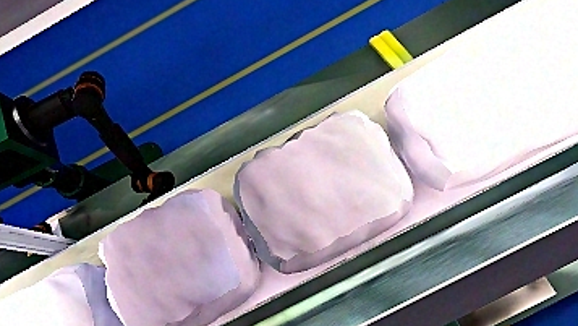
- For the yellow bar at pixel (382, 44) and pixel (272, 218), whose distance to the camera is larger?
- That's the yellow bar at pixel (382, 44).
- How far off is pixel (355, 211) from whoever took this picture?
- Maybe 44.6 inches.
- Say how far pixel (80, 308) is from the yellow bar at pixel (382, 44).
- Around 50.8 inches, point to point.
- Quick sanity check: pixel (310, 172) more than 100 inches out from the camera?
- no
- How far away does pixel (250, 283) sit from the point where this was shot?
- Maybe 45.9 inches.
